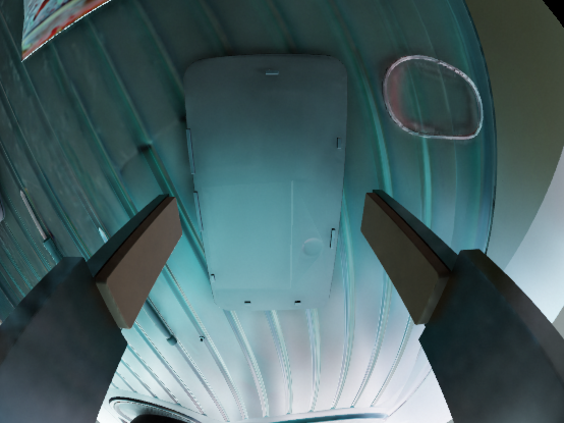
How much approach distance remains between the fingertips and the grey back cover at column 246, row 147? Give it in cm. Just the number.
=> 1.1
How much approach distance remains between the fingertips and the point at column 309, row 308? Give it in cm. Just the number.
=> 1.1
How much approach distance remains between the fingertips and the rubber band at column 454, row 69? Give it in cm. Just the number.
=> 1.0
How much approach distance remains between the fingertips and the screwdriver at column 156, row 320? Give it in cm. Just the number.
=> 0.7
How much approach distance remains between the fingertips and the point at column 394, row 119? Give it in cm. Just the number.
=> 1.2
